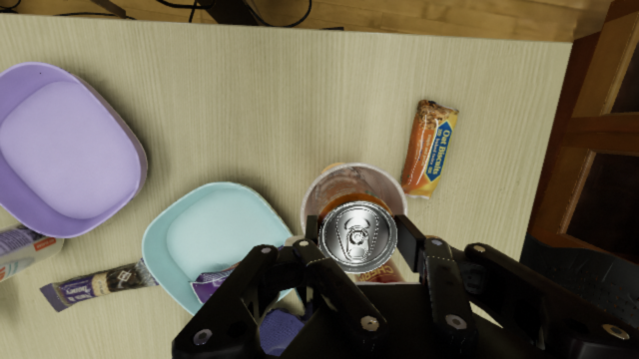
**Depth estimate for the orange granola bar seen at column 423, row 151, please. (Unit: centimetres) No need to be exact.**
28 cm.

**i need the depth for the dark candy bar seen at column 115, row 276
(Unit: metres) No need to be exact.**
0.32 m from the camera.

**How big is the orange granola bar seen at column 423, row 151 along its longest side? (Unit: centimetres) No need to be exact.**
Maybe 12 cm.

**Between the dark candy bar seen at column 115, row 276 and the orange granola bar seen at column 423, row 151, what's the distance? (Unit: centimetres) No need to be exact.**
It's about 44 cm.

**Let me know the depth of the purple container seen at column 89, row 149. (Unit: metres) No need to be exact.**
Roughly 0.29 m from the viewpoint.

